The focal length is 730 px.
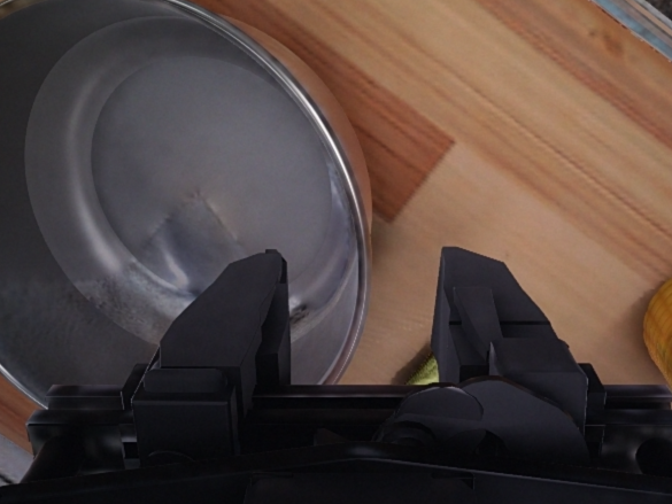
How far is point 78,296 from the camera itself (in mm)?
218

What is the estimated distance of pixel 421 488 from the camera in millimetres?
86

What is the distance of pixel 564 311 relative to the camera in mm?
199

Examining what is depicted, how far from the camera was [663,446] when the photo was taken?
10.4cm

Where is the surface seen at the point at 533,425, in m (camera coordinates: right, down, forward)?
(0.027, 0.023, 0.097)

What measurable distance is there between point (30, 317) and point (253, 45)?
112 millimetres

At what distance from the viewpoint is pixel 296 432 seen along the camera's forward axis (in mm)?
108

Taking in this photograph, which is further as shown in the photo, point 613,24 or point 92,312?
point 92,312

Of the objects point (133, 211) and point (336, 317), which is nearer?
point (336, 317)

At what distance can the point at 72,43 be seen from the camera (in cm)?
18.3

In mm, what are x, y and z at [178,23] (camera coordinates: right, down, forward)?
(-40, -58, 184)

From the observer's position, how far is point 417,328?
213 millimetres

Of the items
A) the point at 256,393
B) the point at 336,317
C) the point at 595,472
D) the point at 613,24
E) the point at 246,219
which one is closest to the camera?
the point at 595,472

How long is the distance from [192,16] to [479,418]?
0.306ft

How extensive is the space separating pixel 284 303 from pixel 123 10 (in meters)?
0.08

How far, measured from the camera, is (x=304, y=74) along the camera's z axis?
16.6cm

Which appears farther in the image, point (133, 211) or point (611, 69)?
point (133, 211)

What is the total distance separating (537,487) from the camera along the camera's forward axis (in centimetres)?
8.9

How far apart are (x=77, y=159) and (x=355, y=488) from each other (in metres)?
0.16

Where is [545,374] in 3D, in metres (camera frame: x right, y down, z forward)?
(0.029, 0.017, 0.101)

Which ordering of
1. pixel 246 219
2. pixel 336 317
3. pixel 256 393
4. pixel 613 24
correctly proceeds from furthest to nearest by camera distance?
pixel 246 219 → pixel 336 317 → pixel 613 24 → pixel 256 393

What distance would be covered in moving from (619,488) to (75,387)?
8.2 cm

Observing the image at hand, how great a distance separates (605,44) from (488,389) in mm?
107
